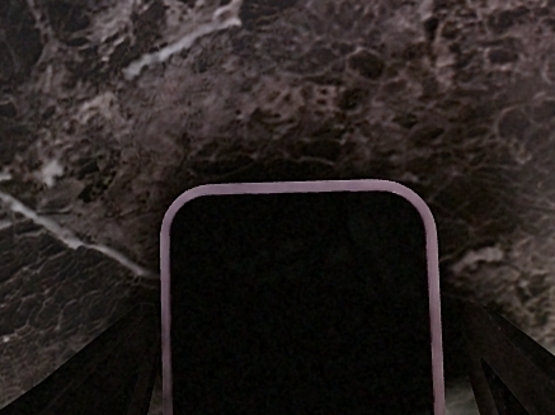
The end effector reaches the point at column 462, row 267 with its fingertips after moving 4.6 centimeters right, 1.3 centimeters up and 1.1 centimeters forward.
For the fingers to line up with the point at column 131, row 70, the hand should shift 5.9 centimeters left.
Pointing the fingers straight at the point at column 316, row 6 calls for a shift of 0.1 centimeters right and 8.1 centimeters up.
